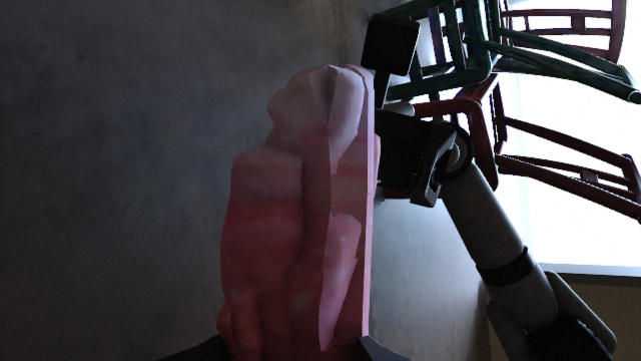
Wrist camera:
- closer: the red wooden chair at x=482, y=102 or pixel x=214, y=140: pixel x=214, y=140
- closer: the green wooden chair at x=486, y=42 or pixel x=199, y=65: pixel x=199, y=65
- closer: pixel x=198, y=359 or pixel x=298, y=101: pixel x=198, y=359
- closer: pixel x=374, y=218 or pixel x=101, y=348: pixel x=101, y=348
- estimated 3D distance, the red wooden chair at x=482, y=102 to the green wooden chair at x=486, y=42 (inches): 7.8
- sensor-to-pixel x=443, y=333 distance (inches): 69.5
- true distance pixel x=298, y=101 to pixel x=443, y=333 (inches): 71.8
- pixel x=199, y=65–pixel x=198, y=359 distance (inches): 24.2
